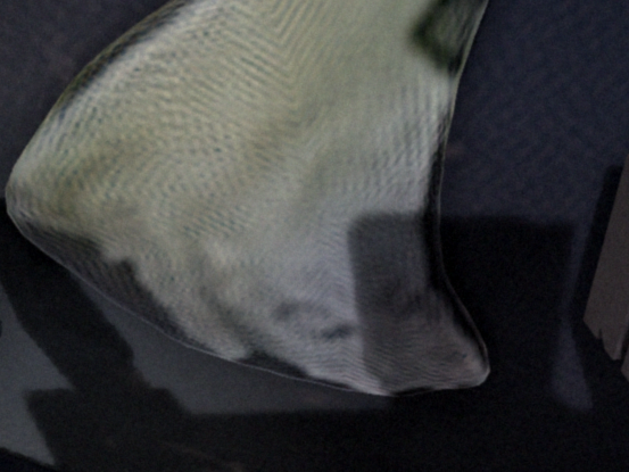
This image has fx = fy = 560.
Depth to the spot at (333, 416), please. Around 10.1 centimetres
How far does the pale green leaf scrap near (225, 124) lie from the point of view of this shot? Around 6.2 centimetres
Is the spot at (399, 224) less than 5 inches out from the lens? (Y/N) Y
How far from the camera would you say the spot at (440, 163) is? Around 6.8 centimetres
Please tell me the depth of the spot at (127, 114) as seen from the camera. Around 6.1 centimetres
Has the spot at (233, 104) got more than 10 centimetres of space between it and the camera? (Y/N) N
